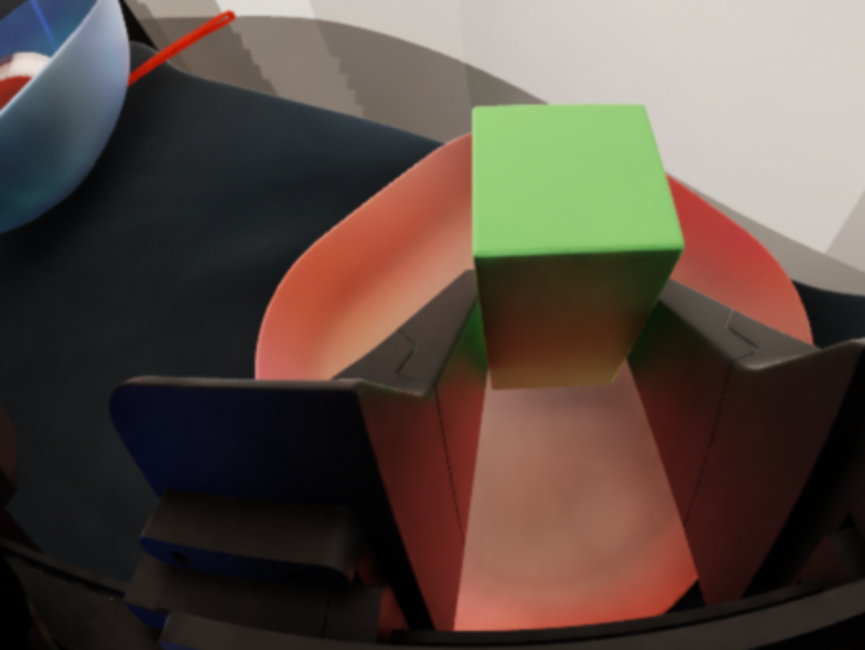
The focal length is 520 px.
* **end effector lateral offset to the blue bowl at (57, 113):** 18 cm left
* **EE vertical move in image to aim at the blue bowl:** Up
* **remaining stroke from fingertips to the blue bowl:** 5 cm
